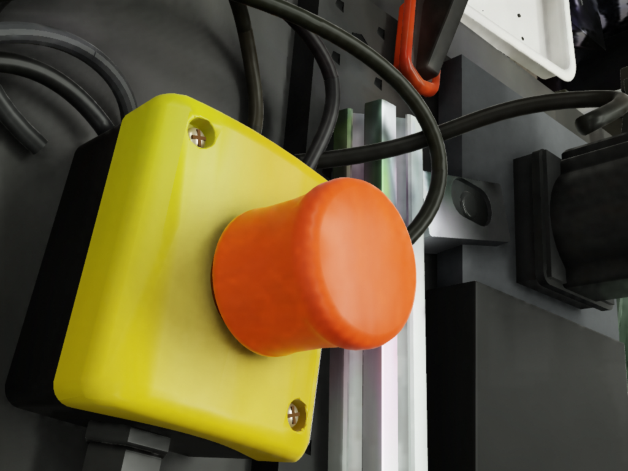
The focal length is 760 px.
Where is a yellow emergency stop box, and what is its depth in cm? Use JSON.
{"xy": [310, 270], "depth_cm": 15.7}
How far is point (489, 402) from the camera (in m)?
0.292
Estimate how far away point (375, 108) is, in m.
0.285
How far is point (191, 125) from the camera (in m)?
0.201
